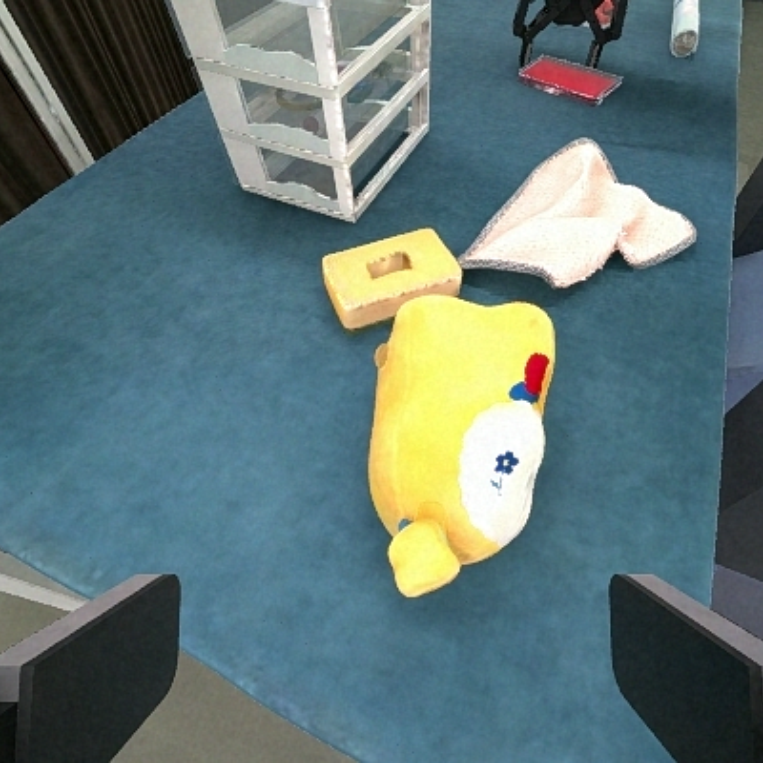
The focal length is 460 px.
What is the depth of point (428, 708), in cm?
24.7
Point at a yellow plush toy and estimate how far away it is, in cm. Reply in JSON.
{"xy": [458, 451], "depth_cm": 23.1}
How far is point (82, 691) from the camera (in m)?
0.064
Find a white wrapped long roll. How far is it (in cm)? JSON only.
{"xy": [678, 44], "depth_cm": 70.2}
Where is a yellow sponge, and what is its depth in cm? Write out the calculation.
Location: (405, 260)
Edge pixels: (329, 299), (453, 257)
Apparent size = √((453 − 329)² + (299 − 257)²) = 131 px
Physical size ≈ 11.4 cm
Depth = focal length × physical size / apparent size = 460 × 11.4 / 131 = 40.0 cm
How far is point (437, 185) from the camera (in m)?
0.525
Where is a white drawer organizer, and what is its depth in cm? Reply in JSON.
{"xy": [329, 151], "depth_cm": 43.1}
